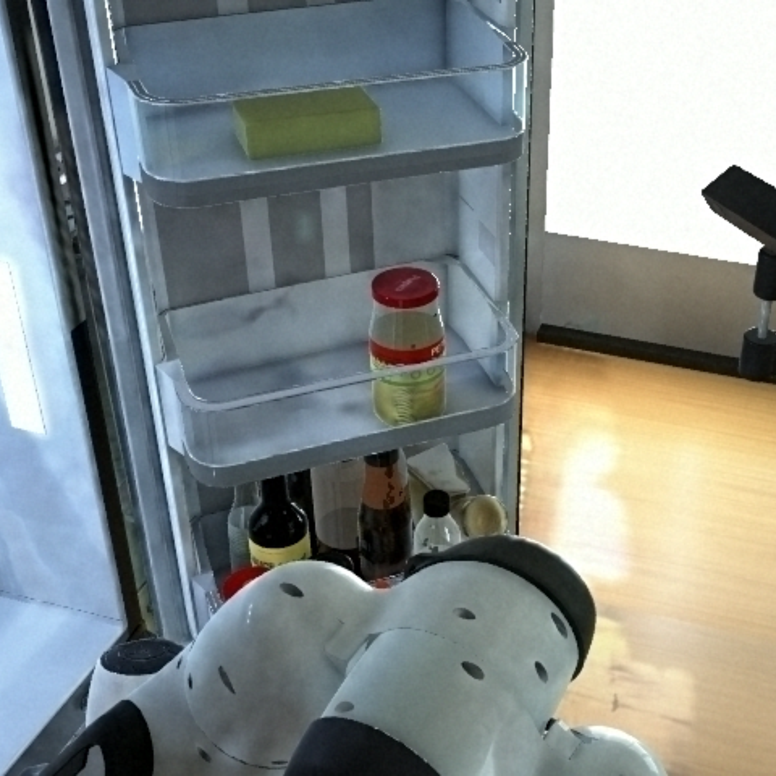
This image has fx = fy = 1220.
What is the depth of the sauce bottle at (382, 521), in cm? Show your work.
Actual size: about 5.9 cm
Edges: (357, 523), (412, 520)
Size in the image = sqrt((412 - 357)^2 + (523 - 520)^2) = 55 px
Distance = focal length * actual size / size in the image = 1220 * 5.9 / 55 = 130.9 cm
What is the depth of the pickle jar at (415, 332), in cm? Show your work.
Actual size: about 7.4 cm
Edges: (368, 335), (444, 331)
Size in the image = sqrt((444 - 368)^2 + (335 - 331)^2) = 76 px
Distance = focal length * actual size / size in the image = 1220 * 7.4 / 76 = 118.8 cm
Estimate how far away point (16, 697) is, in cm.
134.9
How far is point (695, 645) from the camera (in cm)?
266.0
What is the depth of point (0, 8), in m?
1.040
